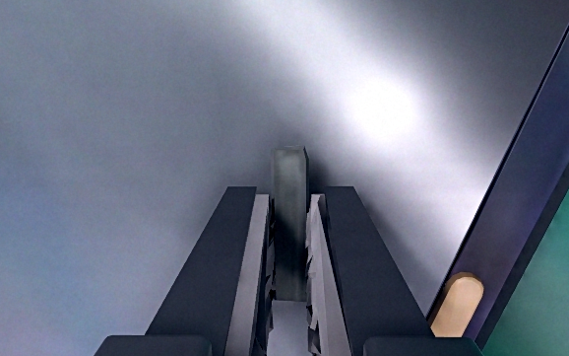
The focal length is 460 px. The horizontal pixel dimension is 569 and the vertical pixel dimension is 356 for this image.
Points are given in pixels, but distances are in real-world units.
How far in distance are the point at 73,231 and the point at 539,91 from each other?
79 mm

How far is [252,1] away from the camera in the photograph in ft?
0.22

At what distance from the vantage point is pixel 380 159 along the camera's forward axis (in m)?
0.07

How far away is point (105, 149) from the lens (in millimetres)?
74

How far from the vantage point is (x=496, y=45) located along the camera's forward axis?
0.07 metres

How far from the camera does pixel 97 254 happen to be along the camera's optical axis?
79mm

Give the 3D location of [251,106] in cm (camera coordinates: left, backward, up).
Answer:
(0.5, -7.2, 1.1)

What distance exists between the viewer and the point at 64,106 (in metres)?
0.07

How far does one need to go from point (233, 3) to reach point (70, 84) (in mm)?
28

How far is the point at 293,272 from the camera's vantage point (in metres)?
0.07

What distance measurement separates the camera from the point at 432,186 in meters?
0.07

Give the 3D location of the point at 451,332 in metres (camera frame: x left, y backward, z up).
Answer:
(-0.029, -0.081, -0.027)

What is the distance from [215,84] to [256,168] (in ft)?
0.05

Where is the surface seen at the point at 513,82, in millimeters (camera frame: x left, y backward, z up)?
(-35, -70, 15)

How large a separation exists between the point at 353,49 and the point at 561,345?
6.8 cm

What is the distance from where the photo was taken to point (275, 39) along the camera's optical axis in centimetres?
6.9

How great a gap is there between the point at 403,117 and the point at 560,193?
0.03 meters

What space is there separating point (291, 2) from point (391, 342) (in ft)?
0.17
